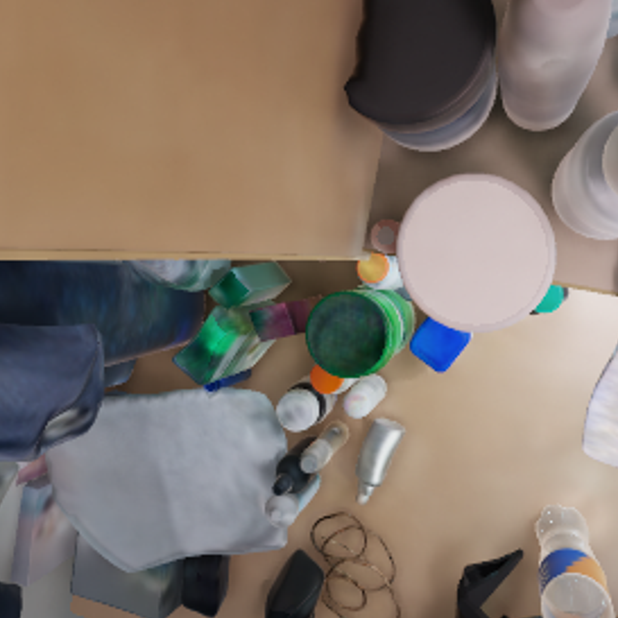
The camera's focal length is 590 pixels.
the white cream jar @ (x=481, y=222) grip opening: 6.8 centimetres
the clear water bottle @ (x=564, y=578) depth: 57.2 centimetres
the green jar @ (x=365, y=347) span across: 10.7 centimetres
